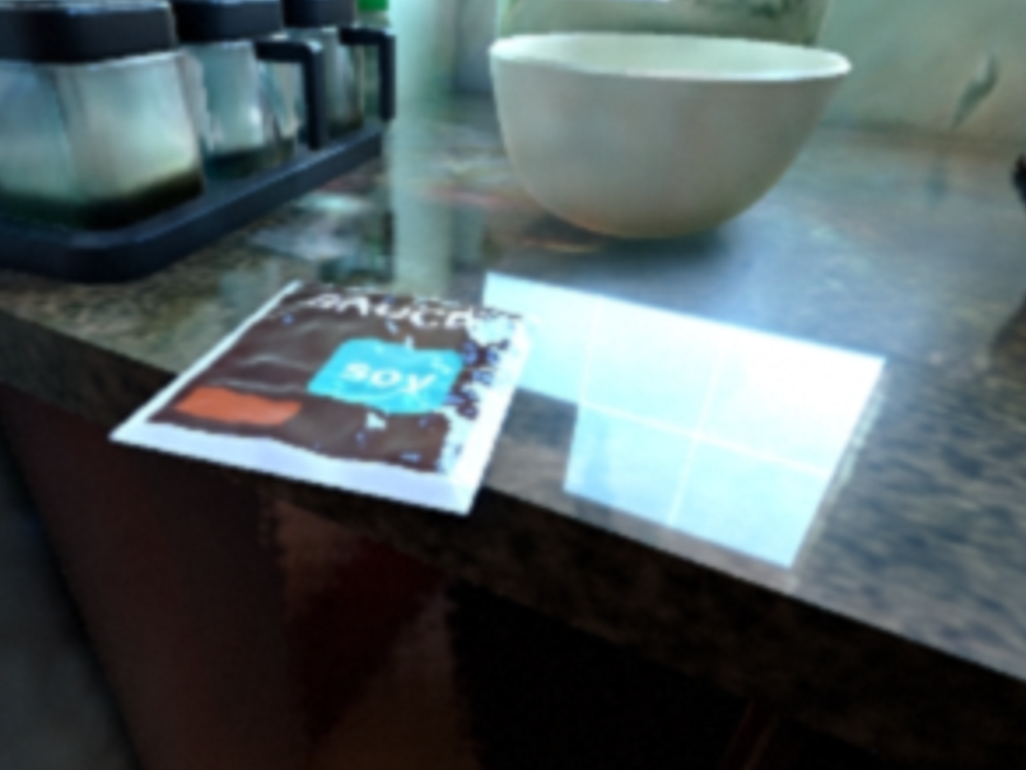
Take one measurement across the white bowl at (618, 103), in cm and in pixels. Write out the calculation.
Real span ≈ 13.1 cm
Edges: (504, 136), (808, 136)
Span in the image = 808 − 504 = 304 px
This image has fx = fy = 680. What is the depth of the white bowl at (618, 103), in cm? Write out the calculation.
Depth = focal length × real span / span in the image = 680 × 13.1 / 304 = 29.3 cm
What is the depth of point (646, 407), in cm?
21.1
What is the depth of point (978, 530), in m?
0.168
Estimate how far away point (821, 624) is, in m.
0.149
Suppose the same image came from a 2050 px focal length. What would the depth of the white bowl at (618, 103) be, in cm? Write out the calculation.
Depth = focal length × real span / span in the image = 2050 × 13.1 / 304 = 88.3 cm
